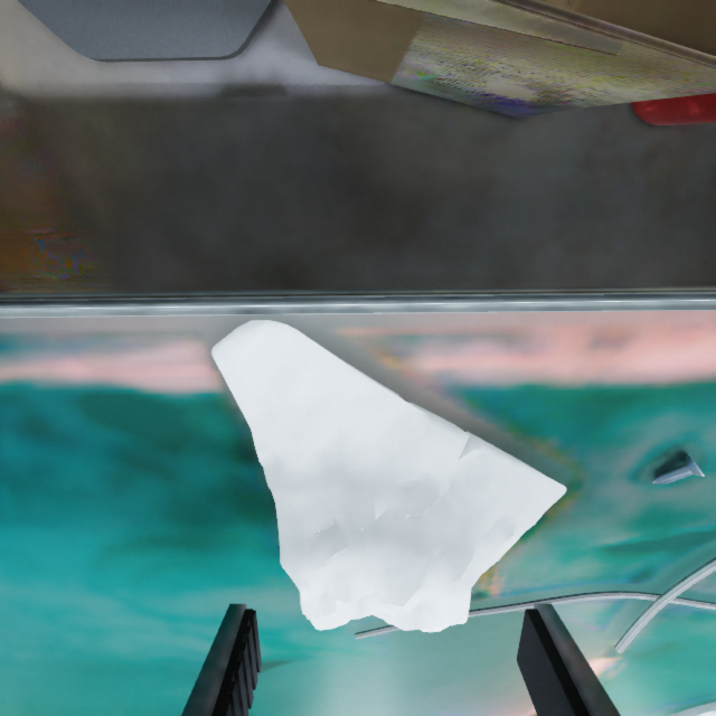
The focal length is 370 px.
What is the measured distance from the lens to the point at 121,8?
0.606 metres

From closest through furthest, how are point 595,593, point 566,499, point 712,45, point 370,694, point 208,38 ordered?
point 566,499
point 595,593
point 370,694
point 712,45
point 208,38

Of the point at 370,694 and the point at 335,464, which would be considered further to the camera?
the point at 370,694

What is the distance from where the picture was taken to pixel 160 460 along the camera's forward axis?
107mm

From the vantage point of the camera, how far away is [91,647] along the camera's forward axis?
16.2 centimetres

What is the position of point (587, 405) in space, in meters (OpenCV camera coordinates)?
(0.060, 0.013, 0.096)

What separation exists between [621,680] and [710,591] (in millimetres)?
77

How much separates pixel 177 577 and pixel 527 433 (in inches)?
5.25

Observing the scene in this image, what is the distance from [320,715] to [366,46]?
2.159ft

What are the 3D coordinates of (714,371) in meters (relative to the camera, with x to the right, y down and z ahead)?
(0.089, 0.003, 0.091)

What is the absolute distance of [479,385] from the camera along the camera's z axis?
93mm

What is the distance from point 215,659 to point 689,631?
19.0 centimetres

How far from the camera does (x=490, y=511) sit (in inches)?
3.99

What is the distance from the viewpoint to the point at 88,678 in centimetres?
17.8

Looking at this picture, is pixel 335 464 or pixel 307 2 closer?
pixel 335 464

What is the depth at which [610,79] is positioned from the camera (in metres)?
0.369

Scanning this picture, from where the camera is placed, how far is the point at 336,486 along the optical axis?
0.099 meters
